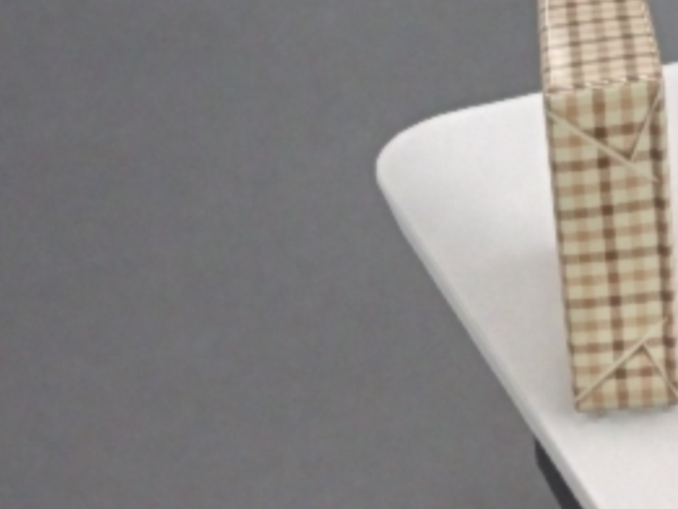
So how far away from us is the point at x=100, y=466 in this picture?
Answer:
Approx. 2.09 meters.
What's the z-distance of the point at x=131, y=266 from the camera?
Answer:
Approx. 2.45 meters.
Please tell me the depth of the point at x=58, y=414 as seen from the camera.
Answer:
Approx. 2.18 meters.
